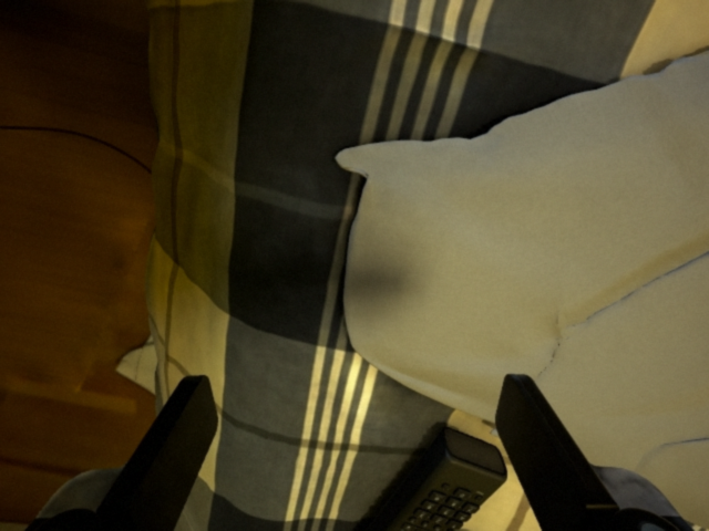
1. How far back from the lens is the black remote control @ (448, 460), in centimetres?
20.7
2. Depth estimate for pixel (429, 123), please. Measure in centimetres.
15.2
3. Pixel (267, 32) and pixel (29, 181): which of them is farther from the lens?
pixel (29, 181)
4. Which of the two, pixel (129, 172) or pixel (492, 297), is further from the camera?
pixel (129, 172)
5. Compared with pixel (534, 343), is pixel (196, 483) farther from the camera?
Yes
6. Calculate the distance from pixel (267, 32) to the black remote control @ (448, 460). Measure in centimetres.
24.4
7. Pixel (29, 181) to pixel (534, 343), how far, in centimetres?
106.4
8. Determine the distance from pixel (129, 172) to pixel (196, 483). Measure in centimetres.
74.4
